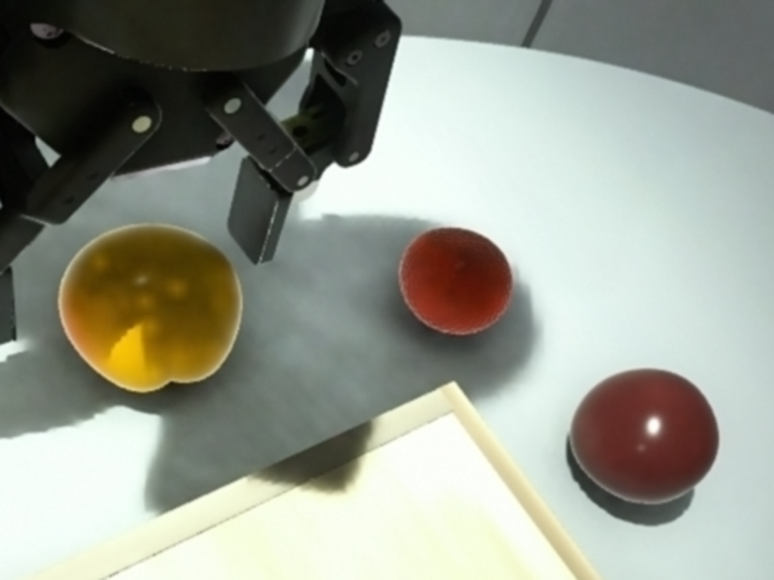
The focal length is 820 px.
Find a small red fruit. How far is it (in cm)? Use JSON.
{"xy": [454, 278], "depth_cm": 31.7}
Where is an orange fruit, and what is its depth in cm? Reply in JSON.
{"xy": [115, 299], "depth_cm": 25.5}
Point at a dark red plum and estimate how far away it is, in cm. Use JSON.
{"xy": [629, 417], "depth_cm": 29.1}
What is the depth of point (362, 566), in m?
0.217
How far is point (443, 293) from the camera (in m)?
0.319
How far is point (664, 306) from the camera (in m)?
0.397
